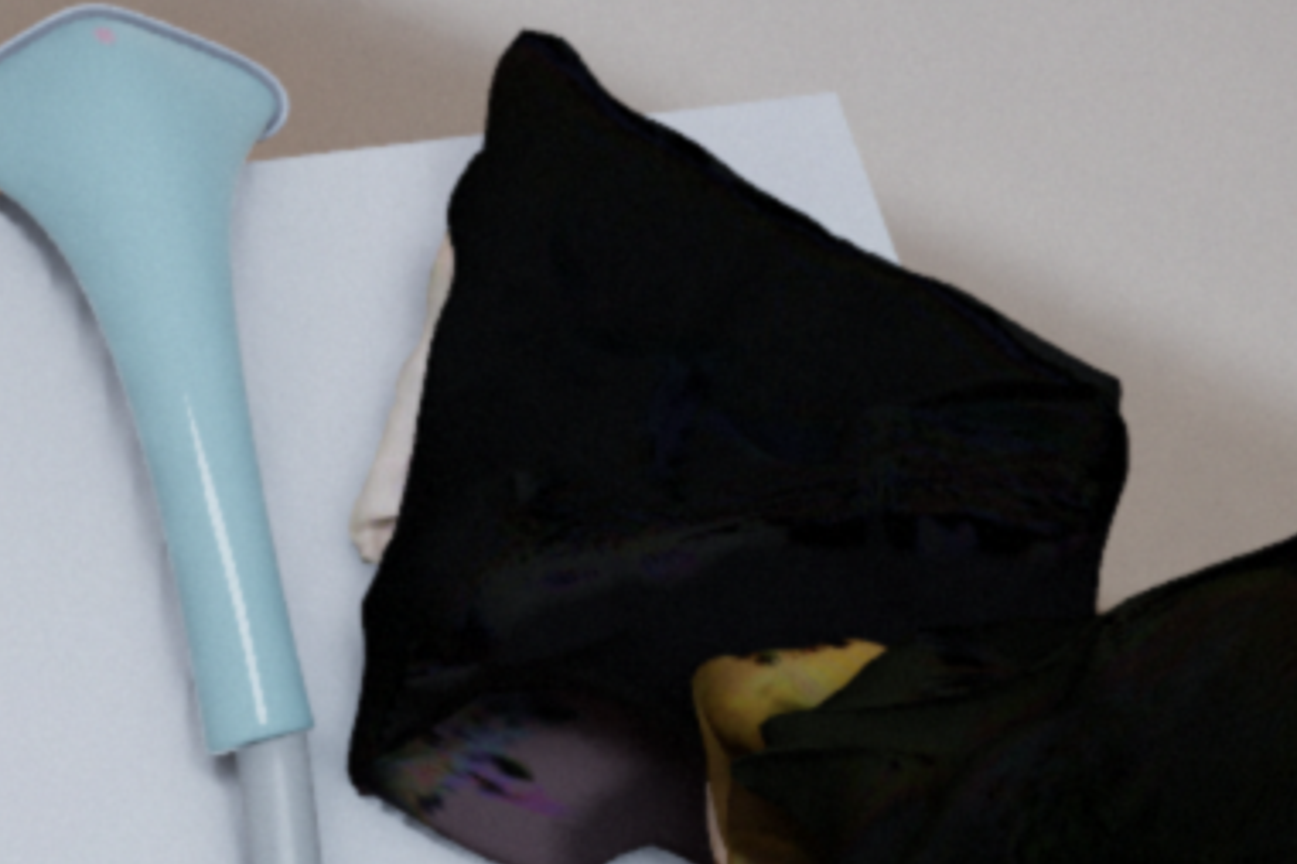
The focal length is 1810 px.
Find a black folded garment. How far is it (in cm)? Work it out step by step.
Pixel: (650, 432)
Edges: (416, 424), (1098, 590)
Apparent size = √((1098 − 416)² + (590 − 424)²) = 702 px
True size ≈ 24.3 cm
Distance from the camera = focal length × true size ÷ apparent size = 1810 × 24.3 ÷ 702 = 62.7 cm
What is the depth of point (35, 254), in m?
0.69
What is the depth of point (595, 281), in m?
0.64
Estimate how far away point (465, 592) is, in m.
0.58
